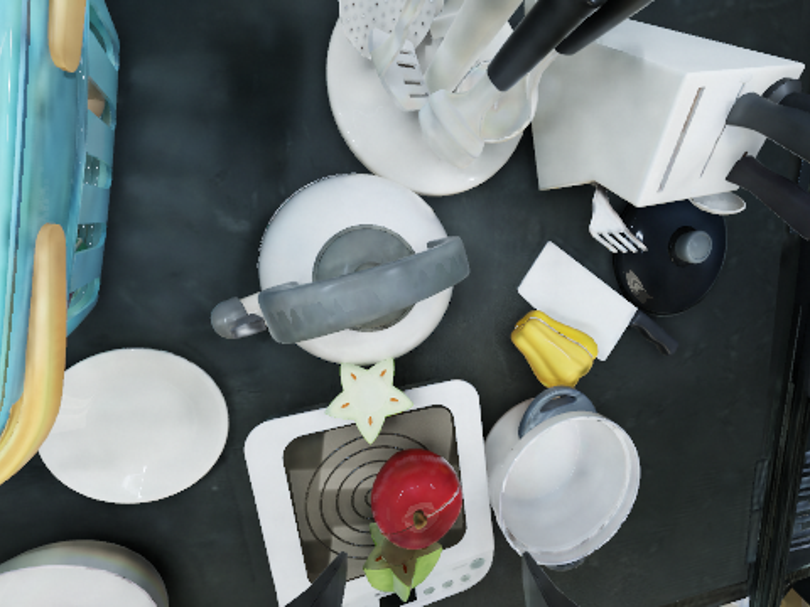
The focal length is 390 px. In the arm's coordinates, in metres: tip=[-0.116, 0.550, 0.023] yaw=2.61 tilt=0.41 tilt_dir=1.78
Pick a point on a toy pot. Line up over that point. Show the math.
Toy pot: at (569, 501)
Spot straight below the gripper: (409, 488)
Offset right in the image ≈ 0.152 m
Offset up in the image ≈ -0.086 m
Image right, in the arm's axes = (cos(yaw), sin(yaw)) = (cos(2.61), sin(2.61)) = (-0.862, 0.507)
Image up, in the arm's axes = (-sin(yaw), cos(yaw)) = (-0.507, -0.862)
Move = offset right * image right + offset up * image up = 0.152 * (-0.862, 0.507) + (-0.086) * (-0.507, -0.862) = (-0.087, 0.151) m
New position = tip + move = (-0.116, 0.550) + (-0.087, 0.151) = (-0.203, 0.701) m
Distance to move = sqrt((-0.087)^2 + 0.151^2) = 0.174 m
Lined up before moving (within 0.02 m)? 0.174 >= 0.02, so no
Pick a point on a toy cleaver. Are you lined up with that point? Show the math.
Toy cleaver: at (576, 285)
Spot straight below the gripper: (409, 488)
Offset right in the image ≈ 0.155 m
Offset up in the image ≈ 0.099 m
Image right, in the arm's axes = (cos(yaw), sin(yaw)) = (cos(2.61), sin(2.61)) = (-0.862, 0.507)
Image up, in the arm's axes = (-sin(yaw), cos(yaw)) = (-0.507, -0.862)
Move = offset right * image right + offset up * image up = 0.155 * (-0.862, 0.507) + 0.099 * (-0.507, -0.862) = (-0.184, -0.007) m
New position = tip + move = (-0.116, 0.550) + (-0.184, -0.007) = (-0.300, 0.543) m
Distance to move = sqrt((-0.184)^2 + (-0.007)^2) = 0.184 m
Lined up (within 0.02 m)? 0.184 >= 0.02, so no
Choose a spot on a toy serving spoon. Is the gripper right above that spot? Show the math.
Toy serving spoon: at (454, 120)
Spot straight below the gripper: (409, 488)
Offset right in the image ≈ 0.030 m
Offset up in the image ≈ 0.198 m
Image right, in the arm's axes = (cos(yaw), sin(yaw)) = (cos(2.61), sin(2.61)) = (-0.862, 0.507)
Image up, in the arm's axes = (-sin(yaw), cos(yaw)) = (-0.507, -0.862)
Move = offset right * image right + offset up * image up = 0.030 * (-0.862, 0.507) + 0.198 * (-0.507, -0.862) = (-0.126, -0.155) m
New position = tip + move = (-0.116, 0.550) + (-0.126, -0.155) = (-0.242, 0.395) m
Distance to move = sqrt((-0.126)^2 + (-0.155)^2) = 0.200 m
Lined up (within 0.02 m)? 0.200 >= 0.02, so no
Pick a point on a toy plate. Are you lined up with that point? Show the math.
Toy plate: at (95, 449)
Spot straight below the gripper: (409, 488)
Offset right in the image ≈ -0.180 m
Offset up in the image ≈ 0.009 m
Image right, in the arm's axes = (cos(yaw), sin(yaw)) = (cos(2.61), sin(2.61)) = (-0.862, 0.507)
Image up, in the arm's axes = (-sin(yaw), cos(yaw)) = (-0.507, -0.862)
Move = offset right * image right + offset up * image up = -0.180 * (-0.862, 0.507) + 0.009 * (-0.507, -0.862) = (0.151, -0.099) m
New position = tip + move = (-0.116, 0.550) + (0.151, -0.099) = (0.035, 0.451) m
Distance to move = sqrt(0.151^2 + (-0.099)^2) = 0.181 m
Lined up (within 0.02 m)? 0.181 >= 0.02, so no
